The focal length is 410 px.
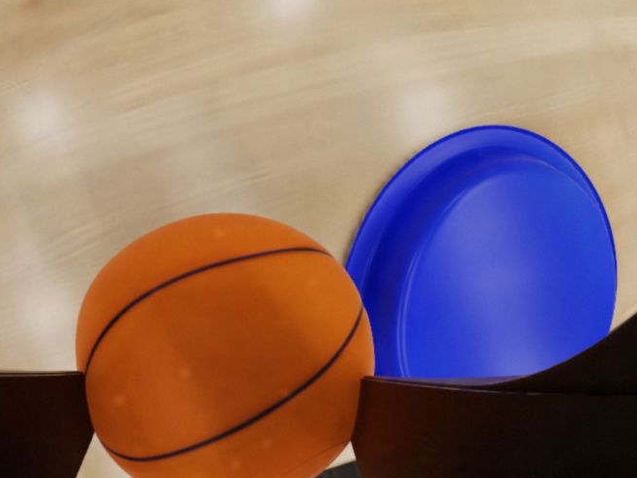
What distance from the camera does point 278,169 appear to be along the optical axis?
21.3 cm

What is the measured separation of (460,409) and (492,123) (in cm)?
22.7

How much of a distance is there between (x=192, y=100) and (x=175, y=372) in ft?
0.555

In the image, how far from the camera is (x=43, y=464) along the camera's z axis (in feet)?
0.201

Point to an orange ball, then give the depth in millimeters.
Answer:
[172,337], 75 millimeters

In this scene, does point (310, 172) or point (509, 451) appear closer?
point (509, 451)

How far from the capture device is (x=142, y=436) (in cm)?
7.3

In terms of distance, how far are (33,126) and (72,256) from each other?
8.0 cm

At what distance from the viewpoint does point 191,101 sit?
0.203 m

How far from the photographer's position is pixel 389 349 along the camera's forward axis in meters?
0.206

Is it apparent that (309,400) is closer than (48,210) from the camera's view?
Yes

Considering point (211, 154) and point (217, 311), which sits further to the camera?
point (211, 154)

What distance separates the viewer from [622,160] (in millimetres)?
261

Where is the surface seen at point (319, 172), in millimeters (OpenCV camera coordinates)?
(1, -35, 217)

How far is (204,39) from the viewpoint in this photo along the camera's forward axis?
0.203 metres

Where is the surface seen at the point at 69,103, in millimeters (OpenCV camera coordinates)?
(-137, -76, 190)

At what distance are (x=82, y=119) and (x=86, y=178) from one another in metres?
0.034

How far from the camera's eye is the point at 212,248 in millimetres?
91
